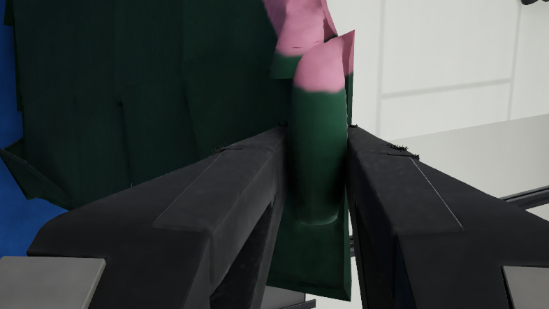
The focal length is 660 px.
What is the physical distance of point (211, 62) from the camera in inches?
8.24

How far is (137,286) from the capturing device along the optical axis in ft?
0.273

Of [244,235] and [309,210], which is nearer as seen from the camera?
[244,235]

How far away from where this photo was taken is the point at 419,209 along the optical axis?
0.322 feet

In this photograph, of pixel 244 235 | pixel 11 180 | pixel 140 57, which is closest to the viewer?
pixel 244 235

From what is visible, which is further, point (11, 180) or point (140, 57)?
point (11, 180)

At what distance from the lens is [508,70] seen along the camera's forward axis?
1927 millimetres

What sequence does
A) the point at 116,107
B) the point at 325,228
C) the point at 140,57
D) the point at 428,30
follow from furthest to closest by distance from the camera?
the point at 428,30 > the point at 116,107 > the point at 140,57 > the point at 325,228

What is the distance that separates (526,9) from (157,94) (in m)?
1.861

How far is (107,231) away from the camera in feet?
0.301

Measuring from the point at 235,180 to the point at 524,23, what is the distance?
6.500 ft

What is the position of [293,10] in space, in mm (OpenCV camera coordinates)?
(5, -35, 161)

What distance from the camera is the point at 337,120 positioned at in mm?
142

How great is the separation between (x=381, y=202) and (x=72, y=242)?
0.151 feet

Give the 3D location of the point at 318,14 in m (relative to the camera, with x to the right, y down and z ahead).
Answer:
(0.011, -0.034, 0.158)

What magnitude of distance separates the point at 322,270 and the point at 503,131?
192.5cm

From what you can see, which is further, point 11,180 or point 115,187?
point 11,180

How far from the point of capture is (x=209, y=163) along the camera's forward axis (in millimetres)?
127

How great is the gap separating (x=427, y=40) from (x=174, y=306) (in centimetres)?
174.9

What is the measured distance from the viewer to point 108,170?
0.328 meters

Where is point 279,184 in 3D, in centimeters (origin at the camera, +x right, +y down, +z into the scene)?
(0.1, 0.7, 14.8)

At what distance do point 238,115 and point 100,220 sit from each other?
110 millimetres

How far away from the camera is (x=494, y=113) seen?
194.4cm
